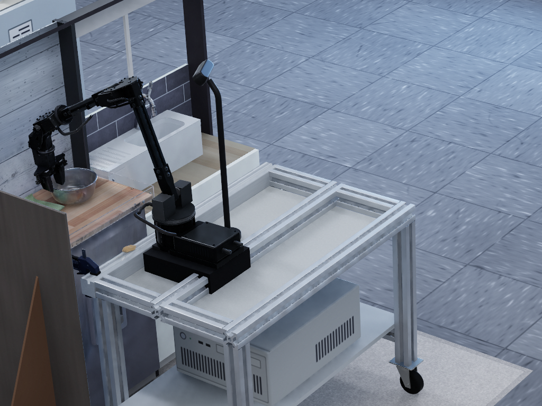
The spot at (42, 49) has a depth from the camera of 13.5 feet.
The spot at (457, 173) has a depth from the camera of 17.5 feet.
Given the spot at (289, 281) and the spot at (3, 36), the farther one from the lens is the spot at (3, 36).
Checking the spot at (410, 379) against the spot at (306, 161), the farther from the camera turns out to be the spot at (306, 161).
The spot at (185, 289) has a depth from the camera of 12.5 feet.
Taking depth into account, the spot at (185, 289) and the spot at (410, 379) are 2.4 feet apart.
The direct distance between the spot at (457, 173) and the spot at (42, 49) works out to 5.4 feet.
